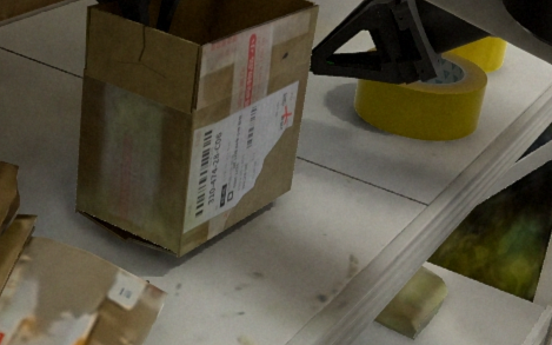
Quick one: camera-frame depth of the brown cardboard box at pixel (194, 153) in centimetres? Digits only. 68
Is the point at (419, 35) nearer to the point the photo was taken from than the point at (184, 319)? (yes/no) no
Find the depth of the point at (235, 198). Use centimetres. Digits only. 74
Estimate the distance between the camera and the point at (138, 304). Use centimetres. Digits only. 63
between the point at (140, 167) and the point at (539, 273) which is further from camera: point at (539, 273)
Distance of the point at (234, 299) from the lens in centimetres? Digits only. 70
